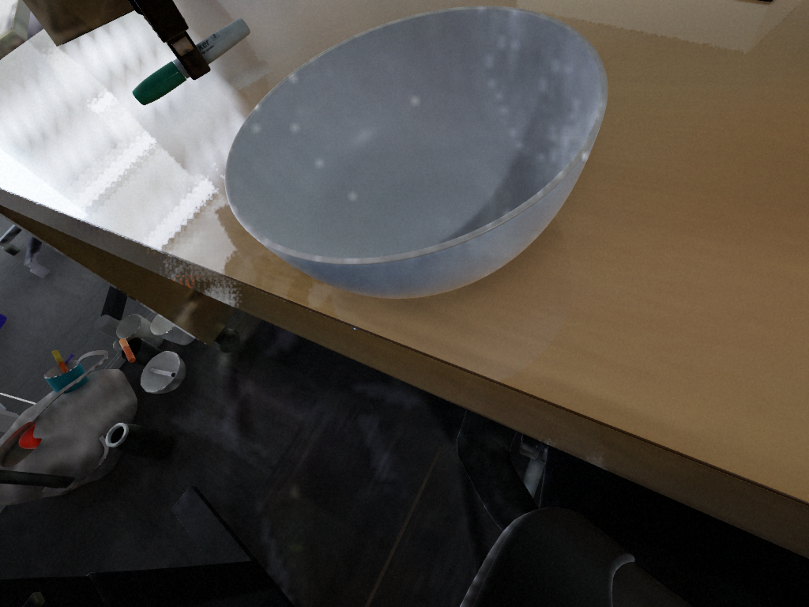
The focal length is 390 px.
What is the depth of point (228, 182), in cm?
18.4
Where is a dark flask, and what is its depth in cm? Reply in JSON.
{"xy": [131, 439], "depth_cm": 103.0}
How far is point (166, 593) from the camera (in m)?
0.616
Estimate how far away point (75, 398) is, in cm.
113.2
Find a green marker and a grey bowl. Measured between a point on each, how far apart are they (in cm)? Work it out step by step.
Green marker: at (218, 46), depth ≈ 41.2 cm
Grey bowl: at (329, 174), depth ≈ 25.4 cm
Offset in the image plane ≈ 23.7 cm
Depth offset = 41.2 - 25.4 = 15.8 cm
Total distance = √(offset in the image plane² + depth offset²) = √(23.7² + 15.8²) = 28.5 cm
